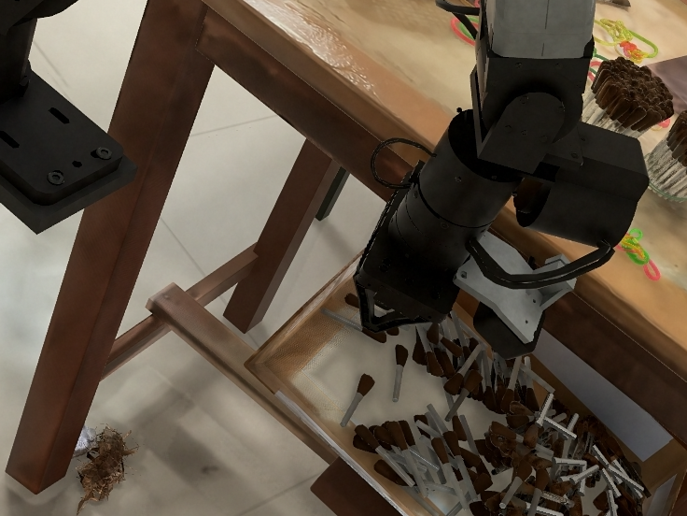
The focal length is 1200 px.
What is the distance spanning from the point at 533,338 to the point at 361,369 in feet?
0.489

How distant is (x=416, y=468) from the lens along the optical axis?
33.45 inches

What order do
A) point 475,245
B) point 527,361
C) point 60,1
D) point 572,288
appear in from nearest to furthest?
1. point 60,1
2. point 475,245
3. point 572,288
4. point 527,361

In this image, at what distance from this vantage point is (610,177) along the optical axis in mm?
730

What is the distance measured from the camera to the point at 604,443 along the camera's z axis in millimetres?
990

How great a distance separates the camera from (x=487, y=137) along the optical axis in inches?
26.99

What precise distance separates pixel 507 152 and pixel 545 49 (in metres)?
0.069

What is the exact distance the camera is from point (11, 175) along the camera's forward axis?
66.6cm

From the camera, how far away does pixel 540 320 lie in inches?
32.63

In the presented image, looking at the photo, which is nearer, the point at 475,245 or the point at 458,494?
the point at 475,245

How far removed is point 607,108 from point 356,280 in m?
0.256

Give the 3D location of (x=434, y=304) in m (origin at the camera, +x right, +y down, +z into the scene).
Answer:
(0.059, 0.030, 0.783)

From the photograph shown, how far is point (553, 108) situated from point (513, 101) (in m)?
0.023

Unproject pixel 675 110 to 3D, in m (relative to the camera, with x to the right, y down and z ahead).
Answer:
(0.287, -0.127, 1.039)

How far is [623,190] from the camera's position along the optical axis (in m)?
0.737

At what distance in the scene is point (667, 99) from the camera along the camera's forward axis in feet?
3.050

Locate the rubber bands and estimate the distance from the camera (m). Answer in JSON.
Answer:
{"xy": [639, 54], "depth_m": 1.069}

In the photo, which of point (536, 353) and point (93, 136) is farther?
point (536, 353)
